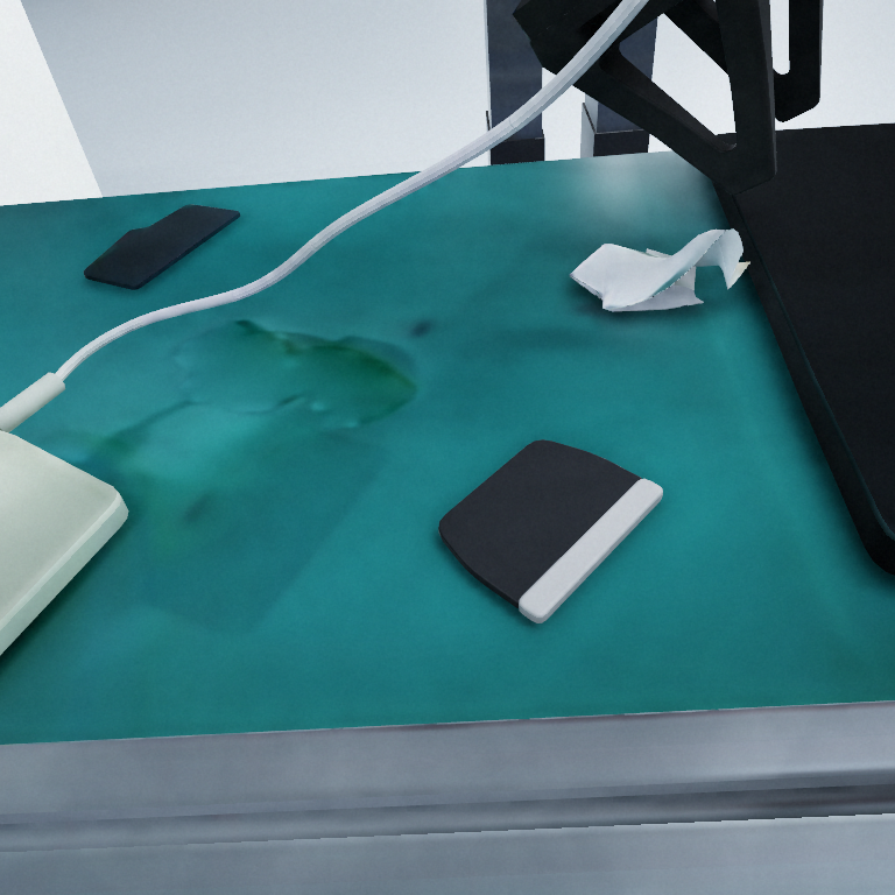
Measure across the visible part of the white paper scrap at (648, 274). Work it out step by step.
Actual span: about 6.1 cm
Edge pixels: (579, 284), (747, 262)
Apparent span = sqrt((747 - 579)^2 + (284 - 262)^2) = 169 px
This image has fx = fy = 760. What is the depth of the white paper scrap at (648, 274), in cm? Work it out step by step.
Distance from the camera = focal length * actual span / apparent span = 760 * 6.1 / 169 = 27.4 cm
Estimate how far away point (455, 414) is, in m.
0.249
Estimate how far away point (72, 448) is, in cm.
25.2
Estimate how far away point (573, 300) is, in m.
0.293
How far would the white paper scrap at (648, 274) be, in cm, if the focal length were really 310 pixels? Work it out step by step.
Distance from the camera = focal length * actual span / apparent span = 310 * 6.1 / 169 = 11.2 cm
